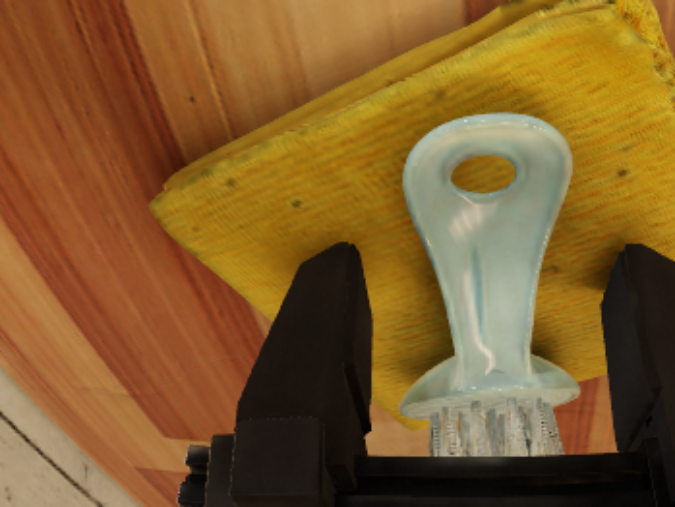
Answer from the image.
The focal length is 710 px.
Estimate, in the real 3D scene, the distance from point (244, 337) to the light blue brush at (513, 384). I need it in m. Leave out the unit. 0.08
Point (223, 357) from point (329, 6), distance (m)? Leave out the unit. 0.12
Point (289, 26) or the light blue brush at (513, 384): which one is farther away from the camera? light blue brush at (513, 384)
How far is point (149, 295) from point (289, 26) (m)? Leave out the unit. 0.09
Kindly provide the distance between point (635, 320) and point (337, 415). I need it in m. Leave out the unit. 0.05
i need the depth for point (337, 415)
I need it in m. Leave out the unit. 0.11
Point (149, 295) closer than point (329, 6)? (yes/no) No.
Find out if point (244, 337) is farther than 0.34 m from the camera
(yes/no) No.
